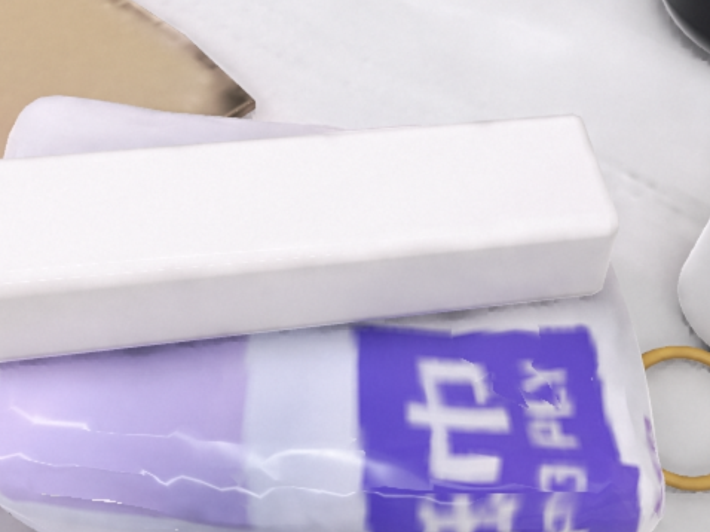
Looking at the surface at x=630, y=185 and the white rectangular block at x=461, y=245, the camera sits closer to the white rectangular block at x=461, y=245.
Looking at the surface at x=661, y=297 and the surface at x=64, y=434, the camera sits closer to the surface at x=64, y=434.
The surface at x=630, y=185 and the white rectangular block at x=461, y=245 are 139 mm apart.
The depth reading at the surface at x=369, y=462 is 133 mm.
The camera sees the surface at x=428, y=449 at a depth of 134 mm.
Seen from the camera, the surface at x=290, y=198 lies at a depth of 138 mm.
